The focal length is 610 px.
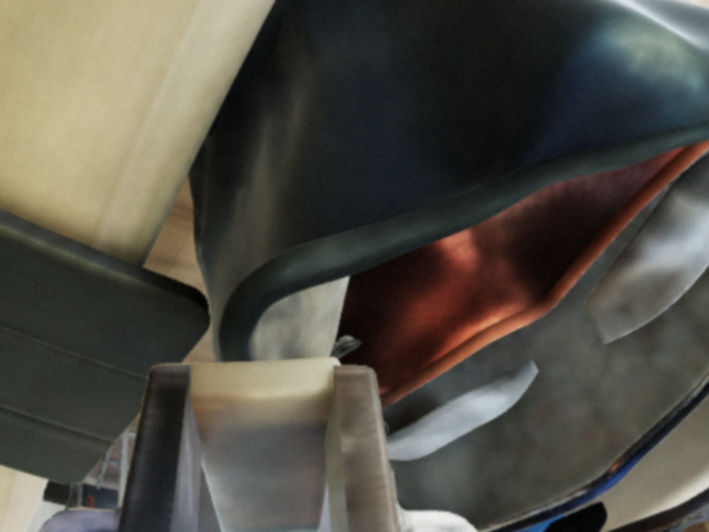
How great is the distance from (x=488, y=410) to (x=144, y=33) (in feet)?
0.74

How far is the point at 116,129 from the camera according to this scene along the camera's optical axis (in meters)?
0.20

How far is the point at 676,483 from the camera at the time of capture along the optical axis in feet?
0.98

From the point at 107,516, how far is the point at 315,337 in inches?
7.08

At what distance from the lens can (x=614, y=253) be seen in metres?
0.30

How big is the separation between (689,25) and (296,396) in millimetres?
151

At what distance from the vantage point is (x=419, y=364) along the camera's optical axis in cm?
29.3

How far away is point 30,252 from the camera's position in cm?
20.9

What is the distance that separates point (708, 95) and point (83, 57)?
186mm

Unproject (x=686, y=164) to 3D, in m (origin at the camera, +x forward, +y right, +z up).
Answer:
(0.221, 0.136, 0.036)

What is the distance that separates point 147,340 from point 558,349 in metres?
0.21

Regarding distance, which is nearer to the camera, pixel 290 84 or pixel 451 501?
pixel 290 84

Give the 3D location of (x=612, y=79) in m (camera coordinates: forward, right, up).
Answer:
(0.126, 0.060, 0.040)

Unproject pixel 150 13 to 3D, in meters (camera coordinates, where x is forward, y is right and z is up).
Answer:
(0.169, -0.063, 0.078)

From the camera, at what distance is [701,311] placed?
26.2 centimetres

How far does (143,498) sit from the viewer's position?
0.07m

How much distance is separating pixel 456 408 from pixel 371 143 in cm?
16.9

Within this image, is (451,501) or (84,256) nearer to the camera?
(84,256)

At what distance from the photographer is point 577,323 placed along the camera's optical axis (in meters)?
0.31

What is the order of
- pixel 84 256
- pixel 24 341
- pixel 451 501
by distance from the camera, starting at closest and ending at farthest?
pixel 84 256
pixel 24 341
pixel 451 501

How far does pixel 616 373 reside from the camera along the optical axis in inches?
11.15

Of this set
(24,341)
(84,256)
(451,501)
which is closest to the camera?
(84,256)
